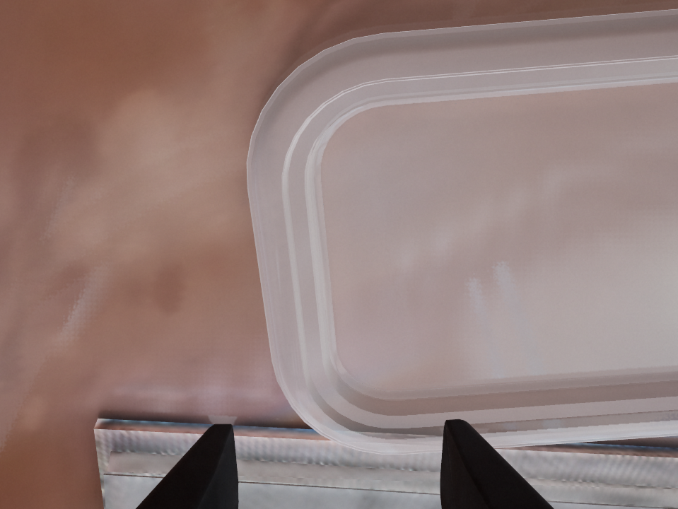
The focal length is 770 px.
- more distant: pixel (x=175, y=276) or pixel (x=15, y=30): pixel (x=175, y=276)
- point-to-point distance pixel (x=175, y=276)–pixel (x=15, y=30): 6.7 centimetres
- depth to pixel (x=294, y=68): 16.8 centimetres
- d(pixel (x=223, y=414), pixel (x=259, y=389)): 1.3 centimetres
- pixel (x=151, y=401) depth: 21.1 centimetres
